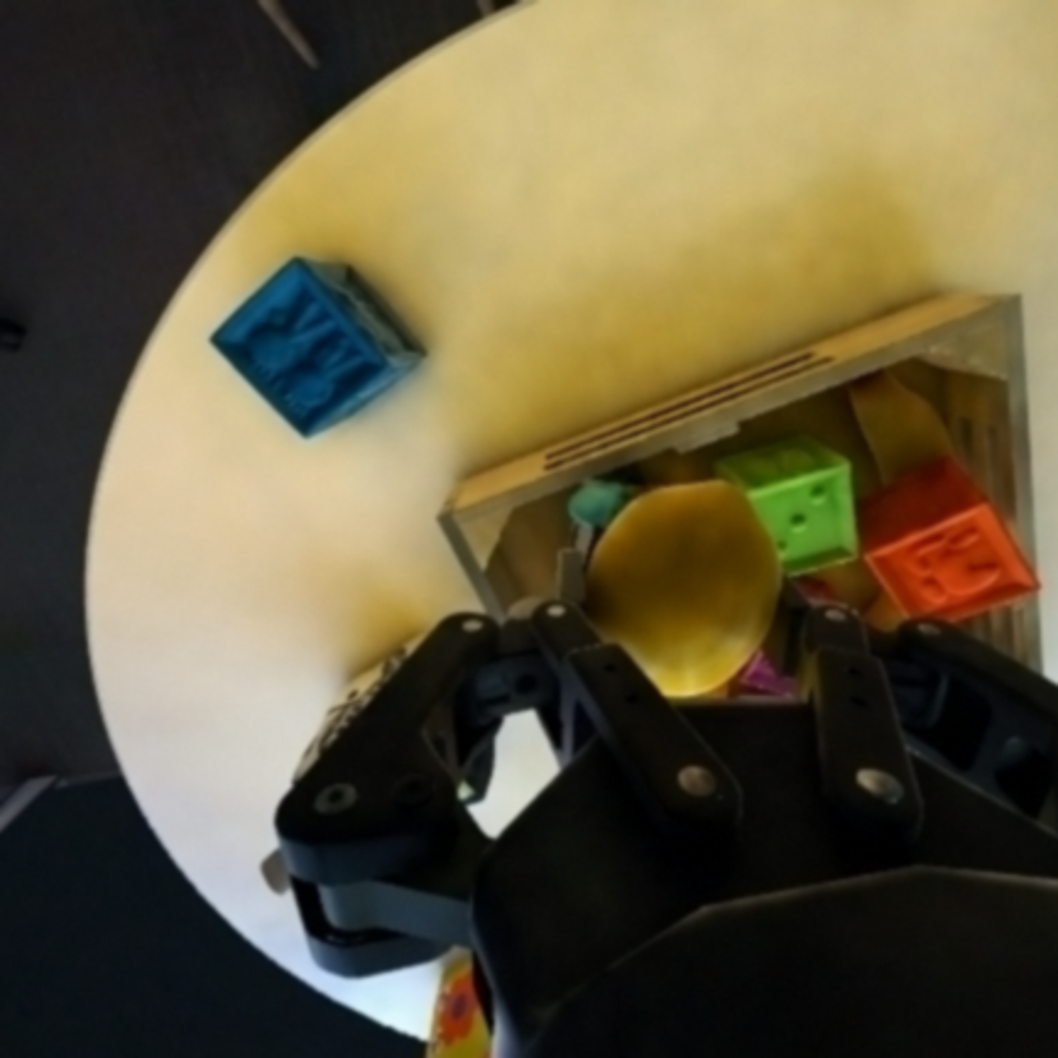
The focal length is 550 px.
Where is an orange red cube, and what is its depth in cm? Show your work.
Location: (951, 552)
Edges: (898, 480), (977, 612)
Size in the image = sqrt((977 - 898)^2 + (612 - 480)^2) = 154 px
True size ≈ 7.4 cm
Depth = focal length * true size / size in the image = 550 * 7.4 / 154 = 26.4 cm
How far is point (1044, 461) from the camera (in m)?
0.326
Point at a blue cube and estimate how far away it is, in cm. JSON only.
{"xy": [344, 346], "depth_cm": 23.7}
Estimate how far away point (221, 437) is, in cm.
30.1
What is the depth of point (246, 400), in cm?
29.4
